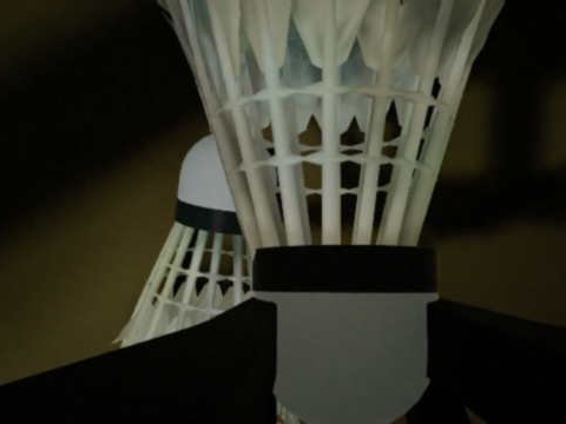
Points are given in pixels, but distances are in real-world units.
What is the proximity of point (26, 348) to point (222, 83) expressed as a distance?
0.479 ft

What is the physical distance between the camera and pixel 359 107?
0.12 m

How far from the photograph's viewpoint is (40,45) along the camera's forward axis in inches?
6.93

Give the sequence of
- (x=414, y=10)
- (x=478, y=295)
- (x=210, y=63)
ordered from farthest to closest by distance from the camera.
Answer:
1. (x=478, y=295)
2. (x=210, y=63)
3. (x=414, y=10)

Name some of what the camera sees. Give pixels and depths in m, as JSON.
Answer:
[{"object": "white shuttlecock", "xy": [353, 332], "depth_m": 0.080}]

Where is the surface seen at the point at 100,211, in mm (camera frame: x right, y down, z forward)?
(-54, 0, 193)

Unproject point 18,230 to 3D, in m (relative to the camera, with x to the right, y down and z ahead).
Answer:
(-0.081, 0.006, 0.197)

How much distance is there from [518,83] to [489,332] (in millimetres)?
125

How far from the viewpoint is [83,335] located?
0.21 m

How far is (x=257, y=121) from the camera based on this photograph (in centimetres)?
11.0

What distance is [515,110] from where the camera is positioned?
0.17 meters

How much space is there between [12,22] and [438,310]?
0.15 meters

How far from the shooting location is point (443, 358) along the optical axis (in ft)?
0.25

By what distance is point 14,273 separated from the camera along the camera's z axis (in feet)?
0.67

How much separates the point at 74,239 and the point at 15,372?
0.186 feet

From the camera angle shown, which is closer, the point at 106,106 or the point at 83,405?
the point at 83,405

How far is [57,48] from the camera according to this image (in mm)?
176

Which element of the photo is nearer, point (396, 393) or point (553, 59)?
point (396, 393)
